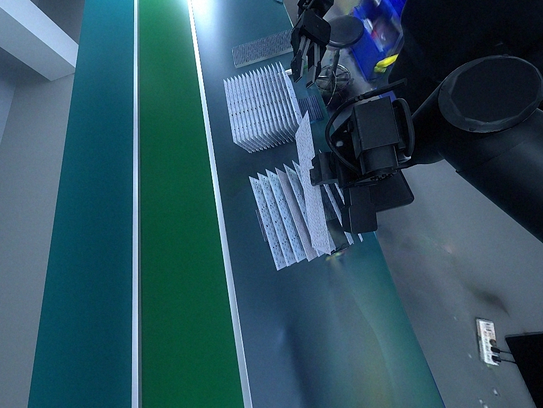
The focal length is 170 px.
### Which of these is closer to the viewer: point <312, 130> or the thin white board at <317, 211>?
thin white board at <317, 211>

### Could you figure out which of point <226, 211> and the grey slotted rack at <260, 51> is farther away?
grey slotted rack at <260, 51>

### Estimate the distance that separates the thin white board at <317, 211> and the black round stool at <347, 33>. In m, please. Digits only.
1.613

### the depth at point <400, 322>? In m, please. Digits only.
0.593

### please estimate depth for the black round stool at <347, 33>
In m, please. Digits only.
1.269

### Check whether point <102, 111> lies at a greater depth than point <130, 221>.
yes

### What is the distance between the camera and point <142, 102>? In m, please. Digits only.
1.082

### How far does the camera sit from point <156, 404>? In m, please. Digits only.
0.651

